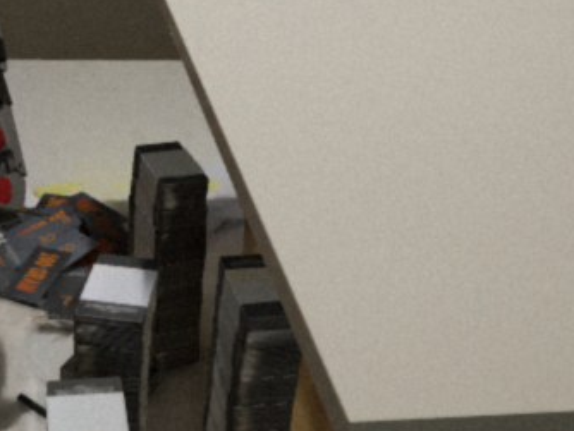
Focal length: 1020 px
the depth at the surface at 153,416?
1008 mm

distance from camera to the surface at 463,387?
354 mm

farther from camera: the surface at 573,30 or the surface at 547,388?
the surface at 573,30

Can you estimate how far the surface at 567,361 is from the surface at 262,237?
137 mm

Does the gap between the lens and the surface at 262,237 exceed 700 mm? Yes or no?
no

